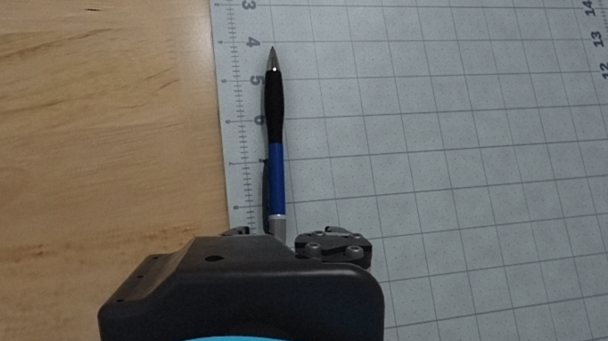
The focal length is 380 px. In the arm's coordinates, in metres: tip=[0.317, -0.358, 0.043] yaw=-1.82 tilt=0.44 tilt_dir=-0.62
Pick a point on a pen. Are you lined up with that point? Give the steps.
Pen: pixel (275, 179)
Going straight down, the gripper lands at: (271, 236)
Offset right in the picture ≈ 0.001 m
Offset up in the picture ≈ 0.031 m
Picture right, in the arm's axes = (cos(yaw), sin(yaw)) = (cos(-1.82), sin(-1.82)) = (-0.247, -0.969)
Picture up, in the arm's axes = (-sin(yaw), cos(yaw)) = (0.969, -0.247)
Move = offset right × picture right + offset up × picture up = 0.001 × (-0.247, -0.969) + 0.031 × (0.969, -0.247) = (0.030, -0.009) m
Target = tip + move = (0.317, -0.358) + (0.030, -0.009) = (0.347, -0.367) m
Length of the move = √(0.030² + (-0.009)²) = 0.031 m
Lined up (within 0.02 m)? 0.031 ≥ 0.02, so no
